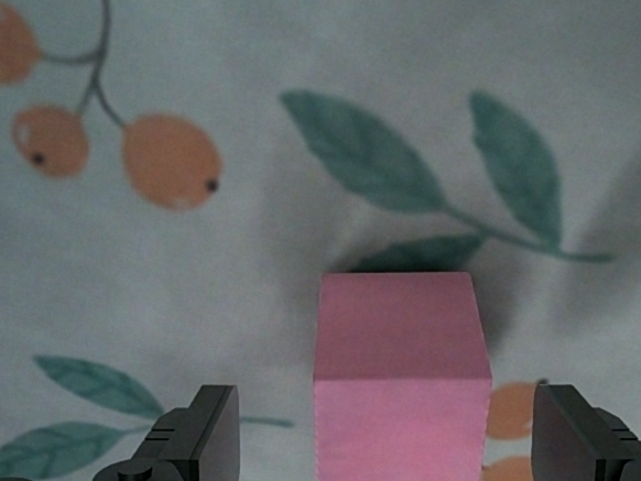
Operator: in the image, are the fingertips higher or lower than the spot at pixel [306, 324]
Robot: In the image, the fingertips appear lower than the spot at pixel [306, 324].
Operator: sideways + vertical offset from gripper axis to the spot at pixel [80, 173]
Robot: To line the gripper up with the spot at pixel [80, 173] in its own frame, it should move 2.6 in left and 2.1 in up.
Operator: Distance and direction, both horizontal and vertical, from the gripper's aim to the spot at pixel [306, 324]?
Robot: 0.7 in left and 0.6 in up to line up with the spot at pixel [306, 324].
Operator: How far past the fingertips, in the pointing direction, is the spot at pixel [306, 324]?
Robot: Still 1.2 in.
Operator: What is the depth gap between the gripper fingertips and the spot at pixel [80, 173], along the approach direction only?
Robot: 0.6 in along the approach axis.
